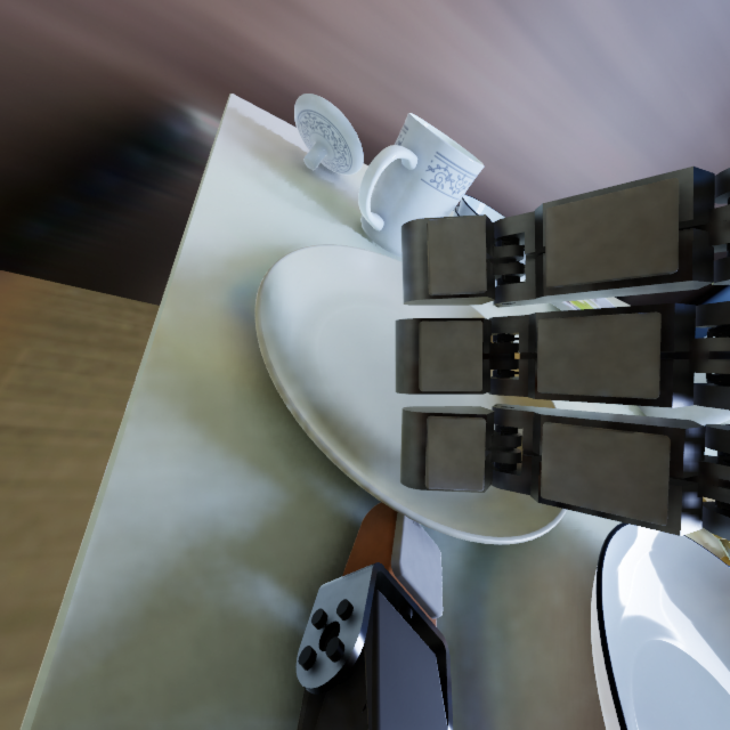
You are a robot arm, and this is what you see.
Along the camera's viewing axis, the white mug lid near x=342, y=153 is 36.4 cm out.
The camera's distance to the spot at pixel x=501, y=357 comes out to 12.9 cm.
From the viewpoint of this photo, the spot at pixel x=631, y=289 is 10.2 cm away.
The camera is separated from the spot at pixel x=184, y=606 by 8.8 cm.
